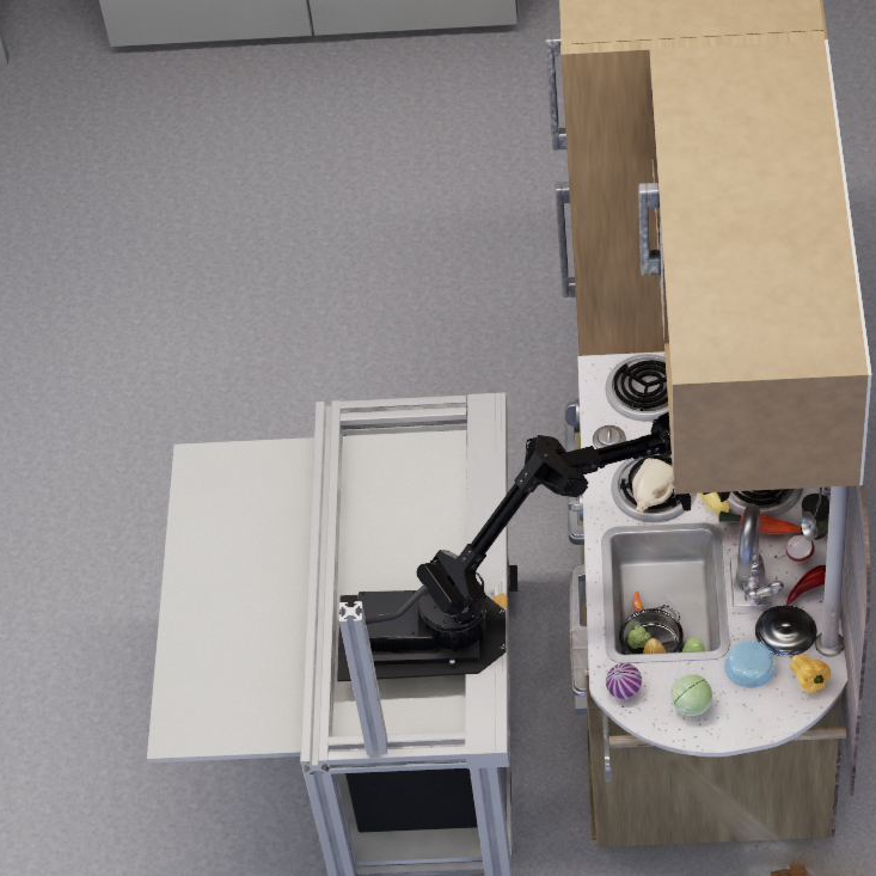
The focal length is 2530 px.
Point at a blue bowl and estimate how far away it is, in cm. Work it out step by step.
Position in the image: (747, 666)
Opposite edges: (732, 647), (767, 682)
Apparent span = √((767 − 732)² + (682 − 647)²) = 49 px
Physical span ≈ 7.4 cm
Distance = focal length × physical span / apparent span = 2530 × 7.4 / 49 = 382.1 cm
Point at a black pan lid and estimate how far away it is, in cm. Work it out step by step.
Position in the image: (792, 626)
Opposite edges: (766, 610), (806, 650)
Apparent span = √((806 − 766)² + (650 − 610)²) = 57 px
Physical span ≈ 9.0 cm
Distance = focal length × physical span / apparent span = 2530 × 9.0 / 57 = 399.5 cm
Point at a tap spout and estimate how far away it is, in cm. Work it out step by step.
Position in the image: (752, 540)
Opposite edges: (747, 579), (750, 504)
Apparent span = √((750 − 747)² + (579 − 504)²) = 75 px
Physical span ≈ 11.2 cm
Distance = focal length × physical span / apparent span = 2530 × 11.2 / 75 = 377.8 cm
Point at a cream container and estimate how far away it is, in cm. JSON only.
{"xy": [650, 494], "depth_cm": 401.5}
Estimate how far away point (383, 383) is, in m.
4.975
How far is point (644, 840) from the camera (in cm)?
430.0
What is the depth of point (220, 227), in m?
5.259
